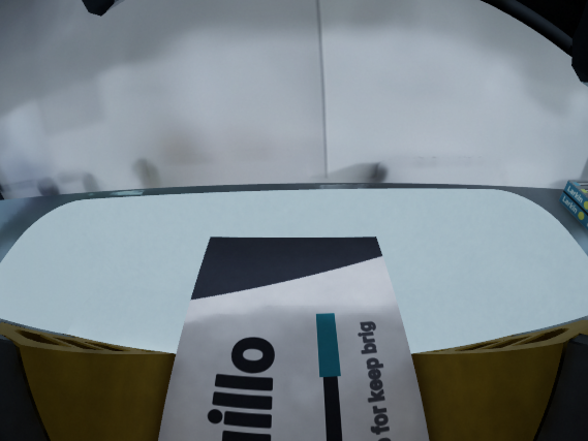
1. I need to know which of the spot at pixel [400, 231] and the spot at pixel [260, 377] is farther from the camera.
the spot at pixel [400, 231]
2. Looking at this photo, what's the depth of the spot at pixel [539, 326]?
3.8 inches
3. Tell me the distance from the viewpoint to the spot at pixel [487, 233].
5.2 inches
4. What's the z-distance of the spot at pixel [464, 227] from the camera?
5.1 inches
